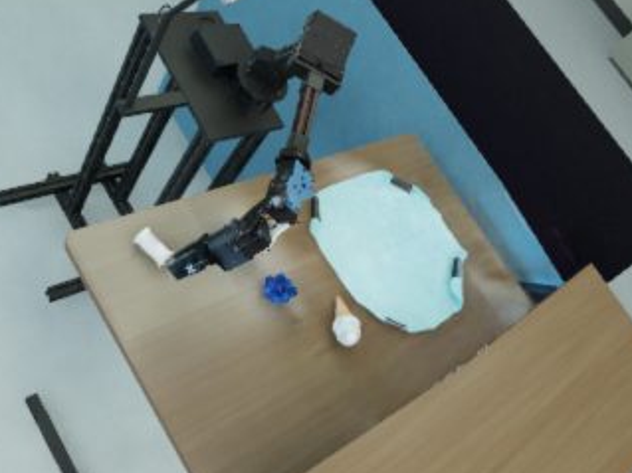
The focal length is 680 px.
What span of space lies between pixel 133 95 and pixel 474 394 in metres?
0.726

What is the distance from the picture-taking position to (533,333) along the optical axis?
3.625 ft

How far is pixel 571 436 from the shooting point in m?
1.026

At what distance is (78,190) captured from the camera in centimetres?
167.6

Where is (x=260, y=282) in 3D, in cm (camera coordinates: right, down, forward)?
(-8.6, 7.1, 104.4)

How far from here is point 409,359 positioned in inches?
43.92

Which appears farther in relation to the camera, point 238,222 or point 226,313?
point 226,313

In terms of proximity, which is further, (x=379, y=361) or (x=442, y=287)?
(x=442, y=287)

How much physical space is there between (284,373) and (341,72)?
443 millimetres

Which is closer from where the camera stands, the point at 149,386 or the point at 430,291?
the point at 149,386

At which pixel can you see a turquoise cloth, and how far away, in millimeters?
(409, 256), 1237 millimeters

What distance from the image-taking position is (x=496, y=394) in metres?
0.992

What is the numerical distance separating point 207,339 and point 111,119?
71.7 centimetres

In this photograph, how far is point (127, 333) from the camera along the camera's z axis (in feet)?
2.925

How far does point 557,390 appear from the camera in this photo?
1063 millimetres

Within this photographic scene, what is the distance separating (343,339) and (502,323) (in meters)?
0.395

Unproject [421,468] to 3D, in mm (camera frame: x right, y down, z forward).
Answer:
(134, 296, 858)

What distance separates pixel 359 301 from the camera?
3.670 feet
